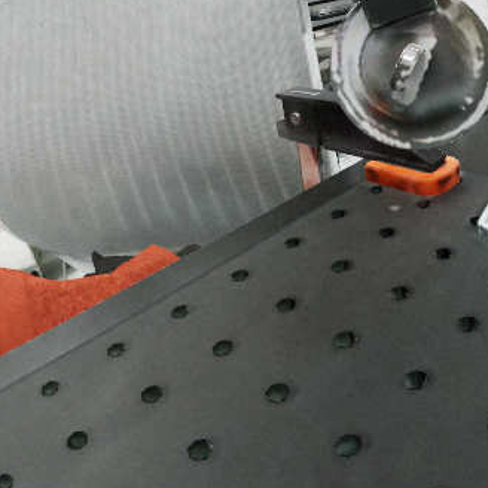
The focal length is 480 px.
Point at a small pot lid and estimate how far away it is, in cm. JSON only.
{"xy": [397, 88], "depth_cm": 13.4}
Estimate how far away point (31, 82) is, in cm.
52.5
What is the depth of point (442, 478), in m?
0.09
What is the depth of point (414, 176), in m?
0.20
